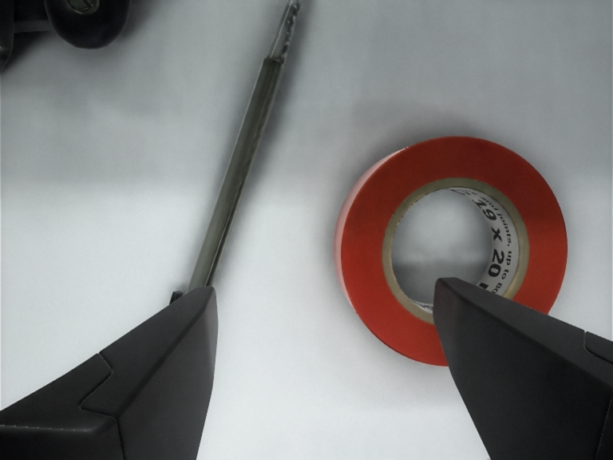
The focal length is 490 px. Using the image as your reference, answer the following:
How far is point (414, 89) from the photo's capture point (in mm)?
155

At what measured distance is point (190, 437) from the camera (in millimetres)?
83

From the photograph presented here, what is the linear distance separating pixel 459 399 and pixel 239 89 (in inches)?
4.81

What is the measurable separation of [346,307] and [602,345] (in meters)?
0.09

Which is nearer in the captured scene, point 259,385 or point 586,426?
point 586,426

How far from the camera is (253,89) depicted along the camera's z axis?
147 mm

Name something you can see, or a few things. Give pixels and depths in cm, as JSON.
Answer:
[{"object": "pen", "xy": [227, 188], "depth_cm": 14.6}, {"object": "red tape roll", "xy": [531, 254], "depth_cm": 14.1}]

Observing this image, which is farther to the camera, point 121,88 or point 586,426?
point 121,88

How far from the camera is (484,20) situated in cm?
15.5

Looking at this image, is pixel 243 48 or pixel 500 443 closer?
pixel 500 443

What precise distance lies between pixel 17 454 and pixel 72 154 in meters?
0.13

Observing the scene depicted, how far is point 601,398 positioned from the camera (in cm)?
6.0

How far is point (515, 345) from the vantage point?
7.7cm

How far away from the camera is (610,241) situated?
6.39 inches

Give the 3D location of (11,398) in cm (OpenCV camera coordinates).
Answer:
(-9.2, 5.2, 15.3)

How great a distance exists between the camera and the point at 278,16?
5.95 inches

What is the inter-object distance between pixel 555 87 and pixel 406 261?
73 mm

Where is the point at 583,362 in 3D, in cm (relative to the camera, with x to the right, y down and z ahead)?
(3.7, 1.8, 6.6)
